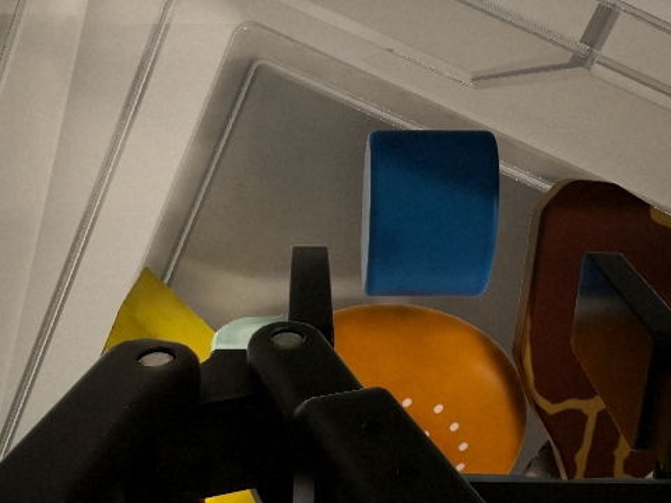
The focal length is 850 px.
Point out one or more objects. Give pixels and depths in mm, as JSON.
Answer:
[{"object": "blue block", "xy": [414, 228], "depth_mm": 192}]

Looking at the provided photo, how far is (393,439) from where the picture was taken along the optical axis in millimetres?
94

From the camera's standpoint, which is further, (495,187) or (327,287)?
(495,187)

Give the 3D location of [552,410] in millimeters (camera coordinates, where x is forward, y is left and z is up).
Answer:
(216, -55, -40)

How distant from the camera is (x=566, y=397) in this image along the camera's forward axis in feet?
0.71

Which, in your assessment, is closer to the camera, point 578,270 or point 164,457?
point 164,457

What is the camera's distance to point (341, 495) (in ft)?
0.30

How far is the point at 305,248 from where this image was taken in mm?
162

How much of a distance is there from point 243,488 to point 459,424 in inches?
4.13

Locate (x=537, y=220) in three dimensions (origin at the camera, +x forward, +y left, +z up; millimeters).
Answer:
(210, -50, 8)

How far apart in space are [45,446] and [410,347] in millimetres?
127

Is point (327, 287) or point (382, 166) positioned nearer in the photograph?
point (327, 287)

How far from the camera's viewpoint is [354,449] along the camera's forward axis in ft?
0.30

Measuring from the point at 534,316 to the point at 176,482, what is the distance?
118 millimetres

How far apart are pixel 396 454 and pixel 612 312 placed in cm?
7.4

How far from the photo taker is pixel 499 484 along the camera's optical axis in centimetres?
9.9

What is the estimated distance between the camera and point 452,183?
0.624ft

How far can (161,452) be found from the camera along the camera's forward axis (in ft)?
0.38
